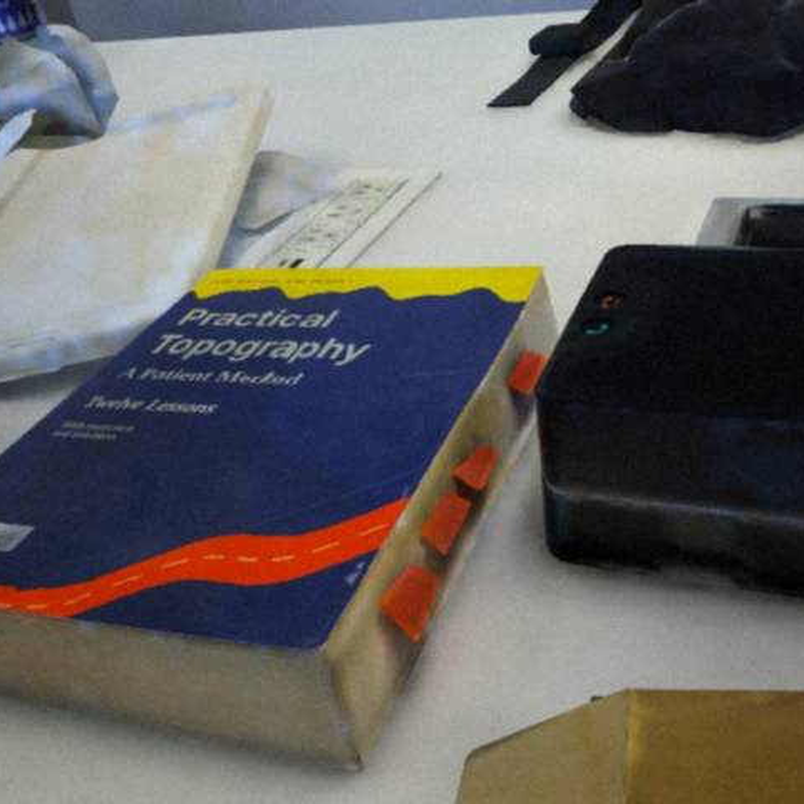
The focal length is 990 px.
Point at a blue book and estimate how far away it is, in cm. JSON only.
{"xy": [82, 566], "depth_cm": 32.2}
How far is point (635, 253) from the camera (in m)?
0.399
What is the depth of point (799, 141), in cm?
66.7
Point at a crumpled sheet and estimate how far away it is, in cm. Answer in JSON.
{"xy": [57, 111], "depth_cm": 42.2}
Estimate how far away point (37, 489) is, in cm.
36.6
